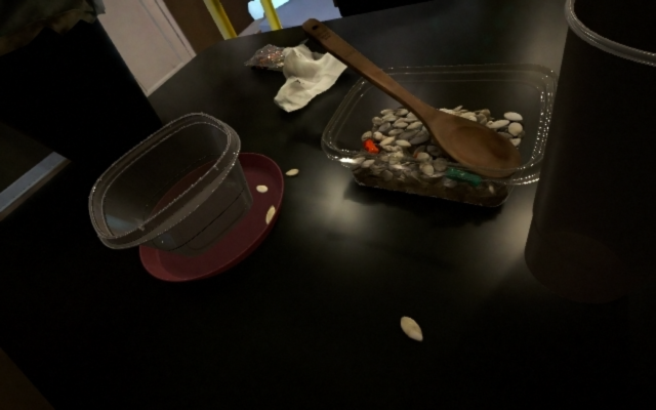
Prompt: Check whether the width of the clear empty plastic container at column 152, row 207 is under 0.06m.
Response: No

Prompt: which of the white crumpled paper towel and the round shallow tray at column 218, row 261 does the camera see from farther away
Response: white crumpled paper towel

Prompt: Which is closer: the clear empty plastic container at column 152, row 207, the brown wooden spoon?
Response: brown wooden spoon

